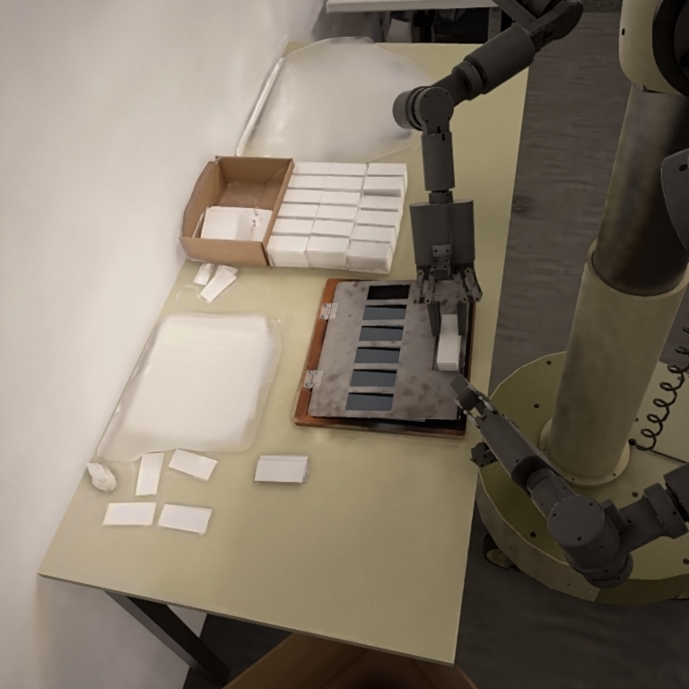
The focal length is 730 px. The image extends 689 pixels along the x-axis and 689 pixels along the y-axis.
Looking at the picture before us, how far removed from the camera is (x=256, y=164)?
1514 mm

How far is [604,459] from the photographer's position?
4.940ft

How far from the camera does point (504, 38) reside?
110.5cm

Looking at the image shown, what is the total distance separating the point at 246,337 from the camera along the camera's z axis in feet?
4.235

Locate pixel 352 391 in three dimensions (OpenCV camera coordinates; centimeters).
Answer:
(1.2, 7.6, 117.7)

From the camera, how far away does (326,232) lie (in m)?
1.372

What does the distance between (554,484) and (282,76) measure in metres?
1.282

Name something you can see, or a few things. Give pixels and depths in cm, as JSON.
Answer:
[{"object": "hinged fixture", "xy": [419, 350], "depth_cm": 119.6}, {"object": "cardboard box", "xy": [267, 172], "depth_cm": 152.6}, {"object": "white plastic sheet", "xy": [230, 379], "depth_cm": 123.8}]

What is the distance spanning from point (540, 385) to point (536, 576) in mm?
436

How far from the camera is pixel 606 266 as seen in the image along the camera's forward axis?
1108 mm

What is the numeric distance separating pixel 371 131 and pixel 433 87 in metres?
0.558

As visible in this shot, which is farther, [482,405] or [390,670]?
[390,670]

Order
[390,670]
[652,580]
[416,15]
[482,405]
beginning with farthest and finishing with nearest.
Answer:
1. [416,15]
2. [390,670]
3. [652,580]
4. [482,405]

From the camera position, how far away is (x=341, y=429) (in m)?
1.161

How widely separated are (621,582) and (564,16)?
2.760 ft

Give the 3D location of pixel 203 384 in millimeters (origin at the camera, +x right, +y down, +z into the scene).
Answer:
(-240, 68, 1238)

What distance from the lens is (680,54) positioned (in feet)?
2.189

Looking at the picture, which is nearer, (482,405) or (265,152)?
(482,405)
